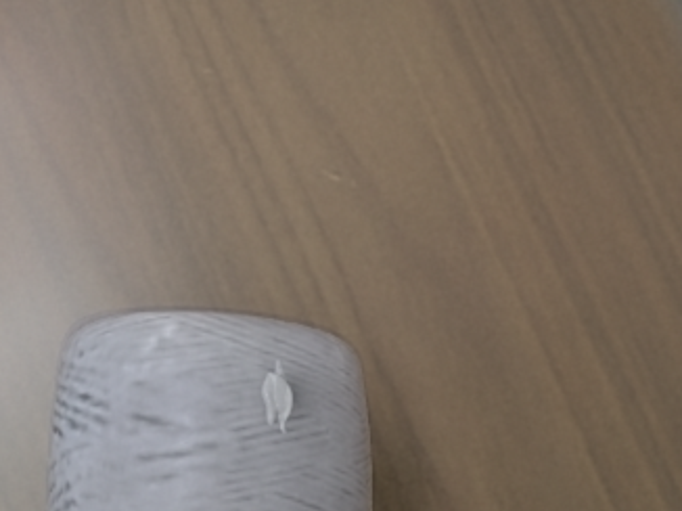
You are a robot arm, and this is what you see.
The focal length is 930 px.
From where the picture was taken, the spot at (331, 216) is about 0.230 m away.
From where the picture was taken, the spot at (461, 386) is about 0.227 m away.
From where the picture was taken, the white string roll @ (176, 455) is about 0.119 m away.
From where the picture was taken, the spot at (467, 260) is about 0.232 m away.
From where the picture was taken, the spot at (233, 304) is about 0.224 m away.
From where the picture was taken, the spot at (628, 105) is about 0.243 m away.
